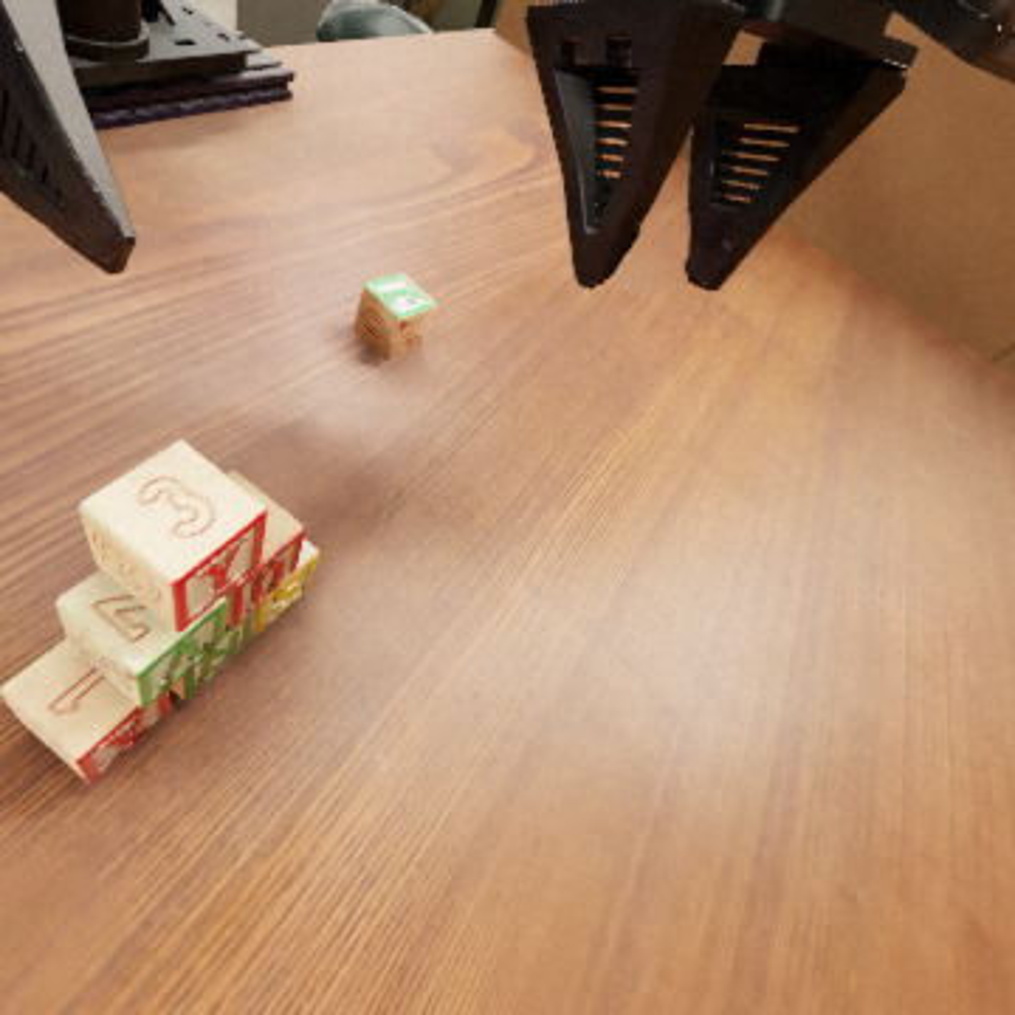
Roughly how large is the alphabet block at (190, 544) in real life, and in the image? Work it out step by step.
Actual size ≈ 4.1 cm
Opposite edges: (122, 476), (232, 586)
Apparent size = sqrt((232 - 122)^2 + (586 - 476)^2) = 156 px
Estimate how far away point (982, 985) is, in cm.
24.0
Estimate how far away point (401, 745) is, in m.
0.219
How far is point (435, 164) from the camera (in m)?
0.489
